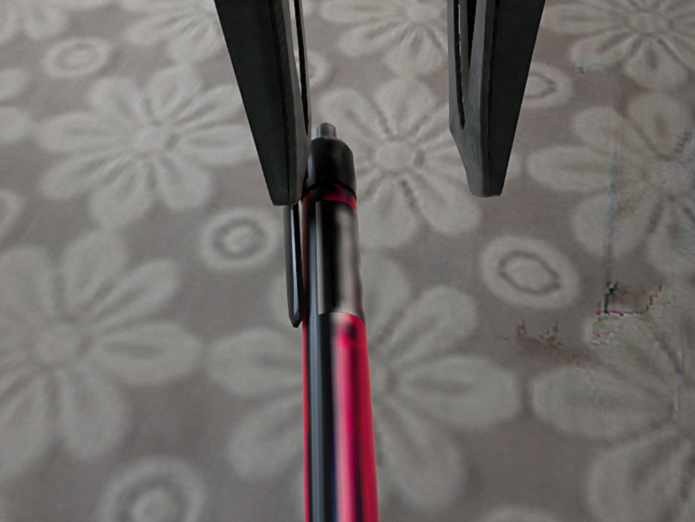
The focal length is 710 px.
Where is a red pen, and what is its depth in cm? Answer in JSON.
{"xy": [332, 254], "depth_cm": 12.0}
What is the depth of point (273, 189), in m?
0.116
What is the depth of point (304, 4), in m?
0.345
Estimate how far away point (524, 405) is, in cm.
21.2
